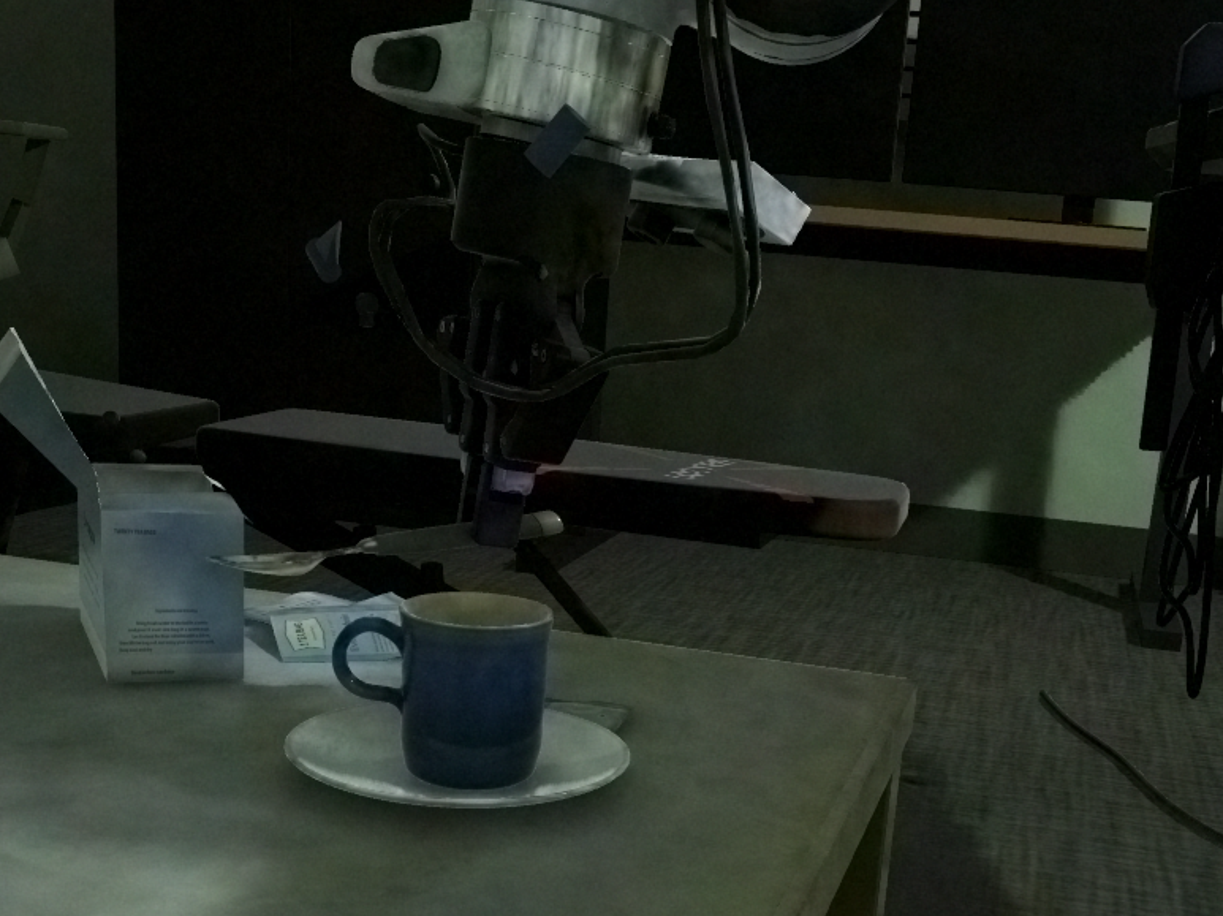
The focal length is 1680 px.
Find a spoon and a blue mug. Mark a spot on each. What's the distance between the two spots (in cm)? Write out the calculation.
Spoon: pixel (412, 540), depth ≈ 75.6 cm
Blue mug: pixel (491, 681), depth ≈ 65.1 cm
Gap across the image ≈ 8.1 cm
Depth gap = 75.6 - 65.1 = 10.5 cm
Distance = √(gap across the image² + depth gap²) = √(8.1² + 10.5²) = 13.3 cm
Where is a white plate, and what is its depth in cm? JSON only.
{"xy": [570, 750], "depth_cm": 71.8}
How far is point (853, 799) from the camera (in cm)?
71.6
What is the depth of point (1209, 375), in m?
0.846
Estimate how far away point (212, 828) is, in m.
0.623
